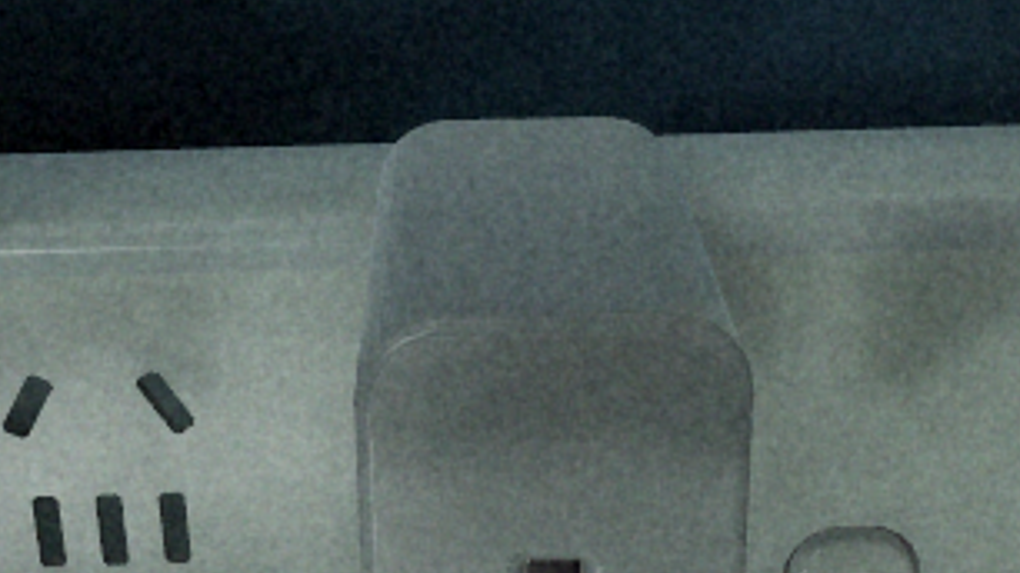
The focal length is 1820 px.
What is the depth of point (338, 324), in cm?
17.9
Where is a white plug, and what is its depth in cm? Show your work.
Position in the image: (615, 348)
Edges: (360, 509), (746, 509)
Size in pixels = 746 − 360 = 386 px
Physical size ≈ 2.8 cm
Distance from the camera = focal length × physical size / size in pixels = 1820 × 2.8 / 386 = 13.2 cm
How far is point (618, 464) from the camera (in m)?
0.129
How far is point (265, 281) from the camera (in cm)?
17.7
